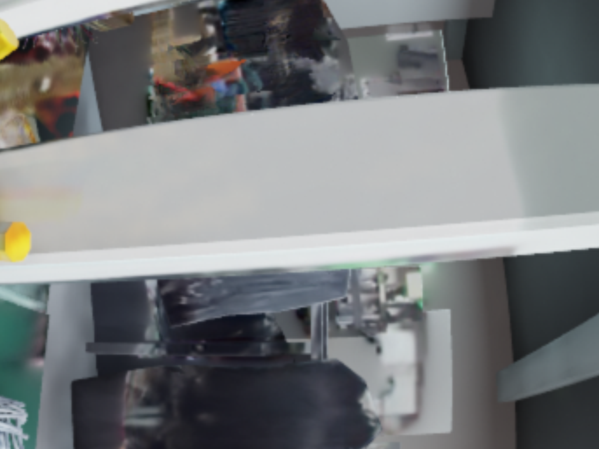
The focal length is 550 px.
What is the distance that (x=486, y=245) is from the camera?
20.4 centimetres

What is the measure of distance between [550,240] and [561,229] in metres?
0.010

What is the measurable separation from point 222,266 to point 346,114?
77mm

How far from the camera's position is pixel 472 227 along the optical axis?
19.4 cm

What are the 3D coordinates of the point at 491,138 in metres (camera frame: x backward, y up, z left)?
(-0.204, 0.032, -0.076)

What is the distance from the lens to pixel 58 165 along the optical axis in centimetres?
22.1

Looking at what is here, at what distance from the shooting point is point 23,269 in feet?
0.703

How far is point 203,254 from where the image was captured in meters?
0.203

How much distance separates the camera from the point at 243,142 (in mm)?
214

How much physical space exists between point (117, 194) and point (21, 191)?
0.161ft

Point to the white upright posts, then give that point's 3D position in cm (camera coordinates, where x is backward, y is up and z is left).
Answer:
(137, 222), at (-20.7, 0.1, 6.3)

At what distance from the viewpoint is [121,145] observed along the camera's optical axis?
220 mm

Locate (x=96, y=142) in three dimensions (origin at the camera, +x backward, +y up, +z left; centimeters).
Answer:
(-22.2, 3.6, 8.7)

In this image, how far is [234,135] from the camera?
0.707 ft
